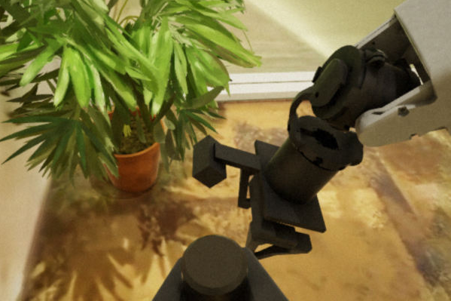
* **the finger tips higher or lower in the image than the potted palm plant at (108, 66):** lower
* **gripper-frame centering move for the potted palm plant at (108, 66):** 13.3 cm left, 2.8 cm down
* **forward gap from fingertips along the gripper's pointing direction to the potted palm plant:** 39.3 cm
